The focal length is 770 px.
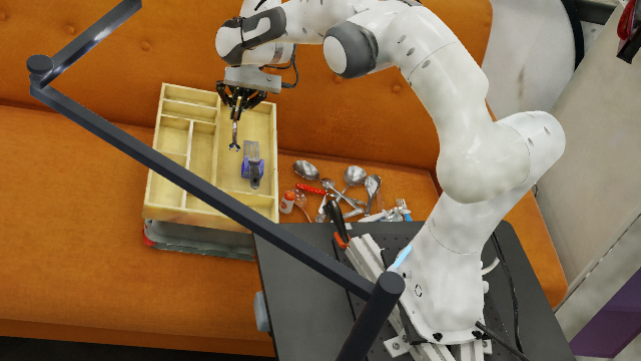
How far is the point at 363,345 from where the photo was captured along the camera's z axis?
3.437ft

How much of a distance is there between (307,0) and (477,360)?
2.428 feet

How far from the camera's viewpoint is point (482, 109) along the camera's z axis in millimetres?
1211

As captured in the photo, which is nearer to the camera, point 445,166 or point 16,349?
point 445,166

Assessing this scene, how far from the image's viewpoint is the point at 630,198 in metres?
1.81

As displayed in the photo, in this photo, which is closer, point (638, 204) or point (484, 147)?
point (484, 147)

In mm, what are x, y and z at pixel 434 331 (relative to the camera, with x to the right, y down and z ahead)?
(205, 271, 1389)

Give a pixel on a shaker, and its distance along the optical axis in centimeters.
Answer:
[287,208], 198.5 centimeters

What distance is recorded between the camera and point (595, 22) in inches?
93.06

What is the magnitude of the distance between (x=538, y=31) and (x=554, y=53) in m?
0.10

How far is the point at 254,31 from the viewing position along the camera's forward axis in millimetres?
1573

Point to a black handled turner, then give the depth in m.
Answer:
(253, 164), 1.846 m

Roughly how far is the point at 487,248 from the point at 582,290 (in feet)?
1.65

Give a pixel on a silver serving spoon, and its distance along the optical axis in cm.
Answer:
(304, 171), 213.1 cm

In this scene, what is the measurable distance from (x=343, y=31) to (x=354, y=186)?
843 mm

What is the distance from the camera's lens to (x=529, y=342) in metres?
1.52

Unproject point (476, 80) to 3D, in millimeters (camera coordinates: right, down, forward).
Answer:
(250, -160, 1240)

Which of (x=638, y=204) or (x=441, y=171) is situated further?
(x=638, y=204)

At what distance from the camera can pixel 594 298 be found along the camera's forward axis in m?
2.06

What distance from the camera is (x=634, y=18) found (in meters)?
1.69
